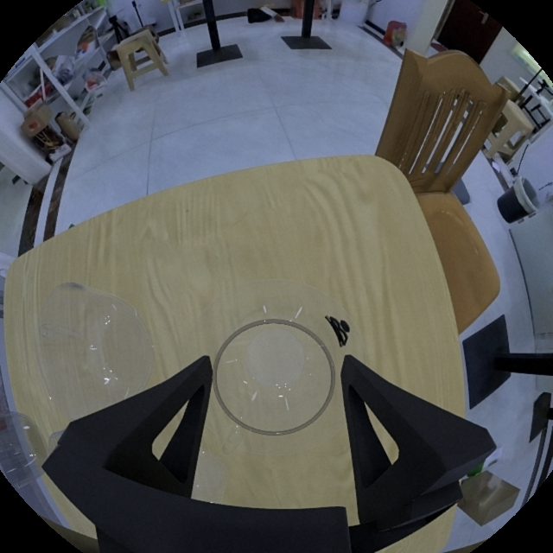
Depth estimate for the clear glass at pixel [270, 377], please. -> About 15.8 centimeters
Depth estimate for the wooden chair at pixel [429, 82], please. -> About 24.6 centimeters
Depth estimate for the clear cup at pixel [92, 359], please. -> About 16.4 centimeters
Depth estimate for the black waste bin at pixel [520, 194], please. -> About 80.8 centimeters
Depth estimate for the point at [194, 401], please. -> About 9.1 centimeters
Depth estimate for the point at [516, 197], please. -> About 85.4 centimeters
